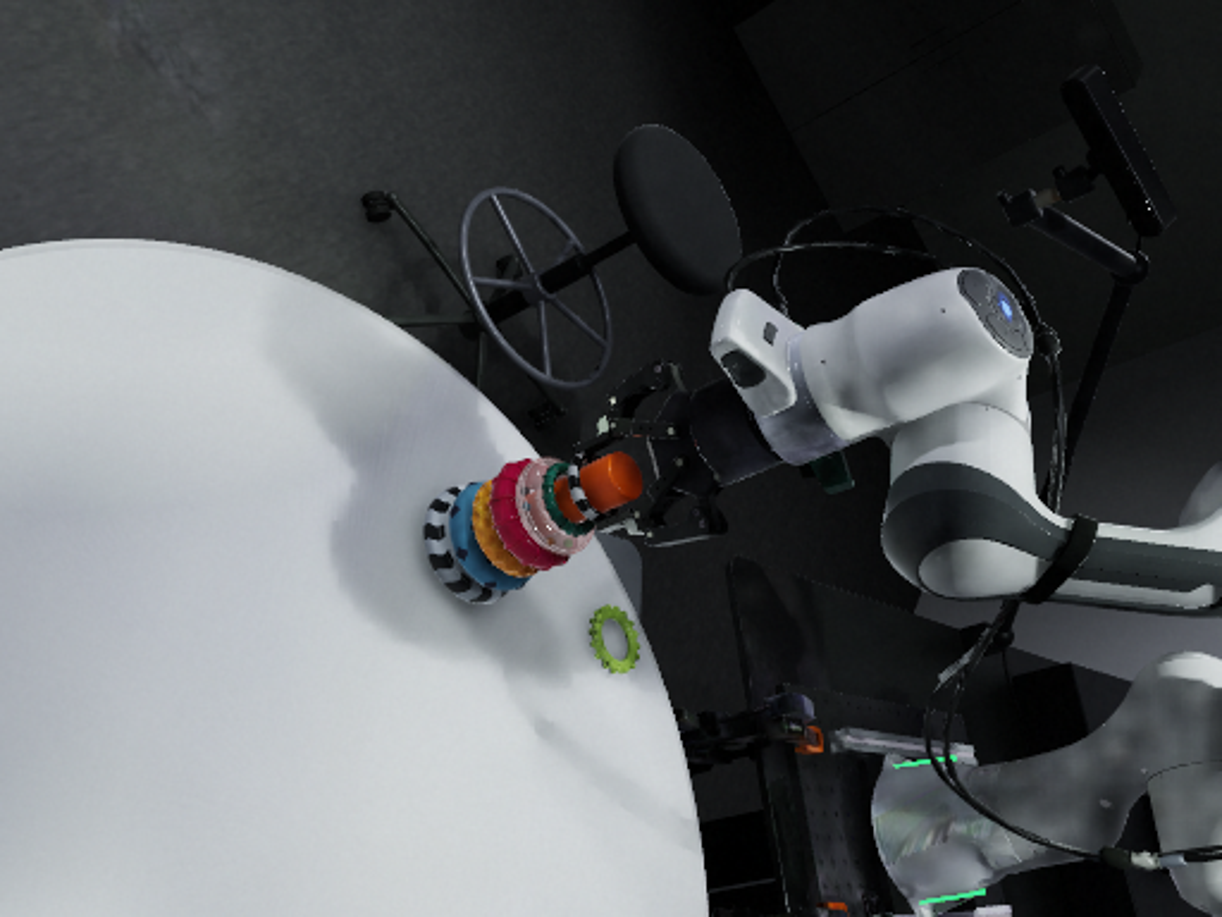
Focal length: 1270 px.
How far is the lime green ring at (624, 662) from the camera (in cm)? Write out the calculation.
Real span ≈ 6.5 cm
Edge pixels: (613, 606), (613, 672)
Span in the image = 672 - 606 = 66 px
Distance = focal length * real span / span in the image = 1270 * 6.5 / 66 = 125.1 cm
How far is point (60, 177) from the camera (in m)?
2.227
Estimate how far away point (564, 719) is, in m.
1.134
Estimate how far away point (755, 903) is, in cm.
239.7
